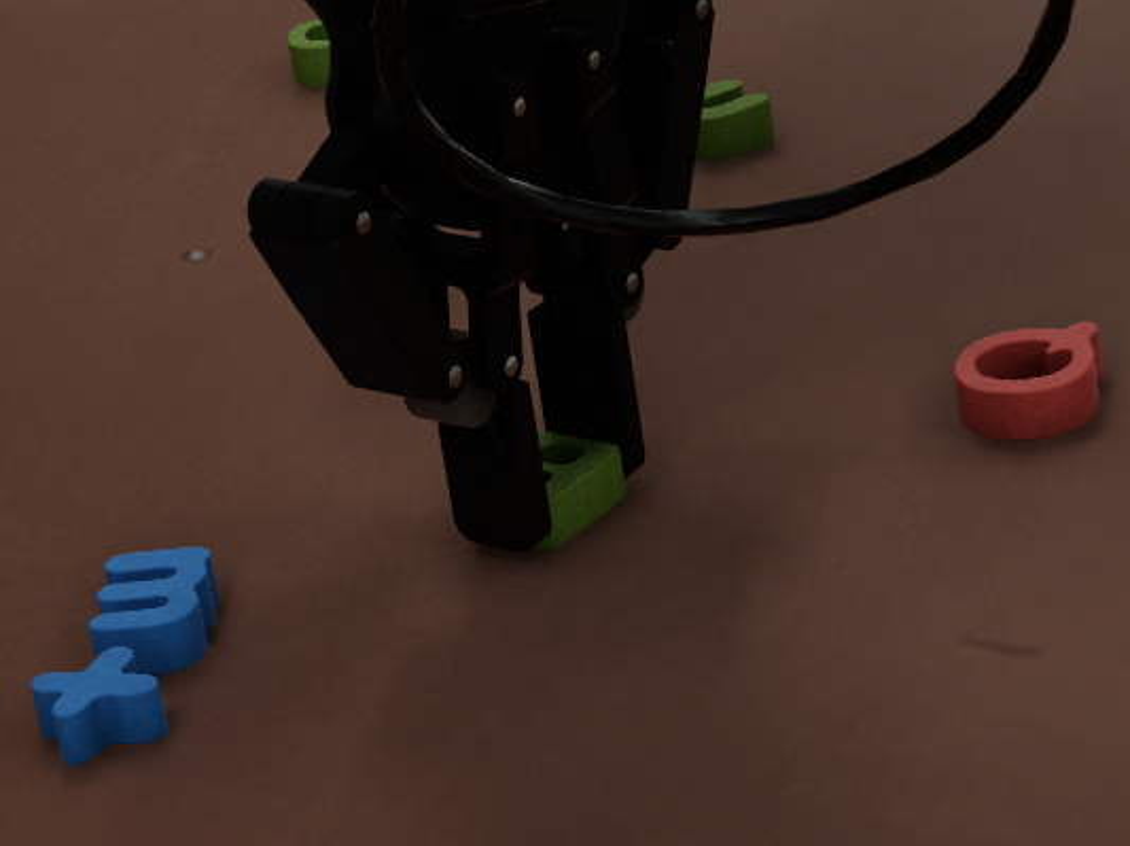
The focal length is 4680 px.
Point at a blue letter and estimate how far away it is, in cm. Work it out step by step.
Location: (145, 609)
Edge pixels: (100, 610), (214, 610)
Span in the image = 214 − 100 = 114 px
Actual span ≈ 2.4 cm
Depth = focal length × actual span ÷ span in the image = 4680 × 2.4 ÷ 114 = 98.5 cm
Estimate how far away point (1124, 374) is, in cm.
105.8
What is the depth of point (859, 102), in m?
1.226
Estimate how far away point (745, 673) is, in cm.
95.6
